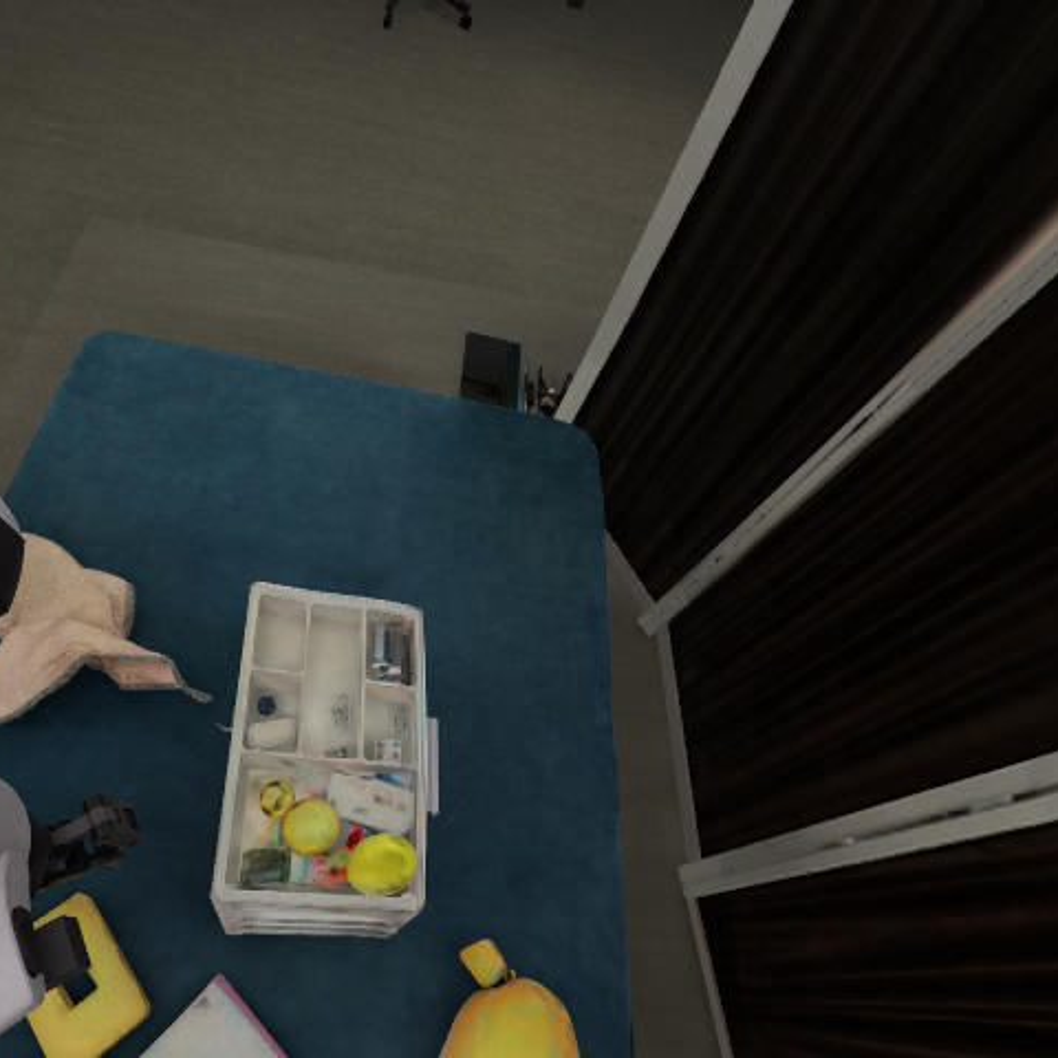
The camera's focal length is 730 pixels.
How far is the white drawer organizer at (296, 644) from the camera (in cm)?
58.5
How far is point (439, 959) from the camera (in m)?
0.639
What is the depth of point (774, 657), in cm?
123.7
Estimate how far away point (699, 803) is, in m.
1.409
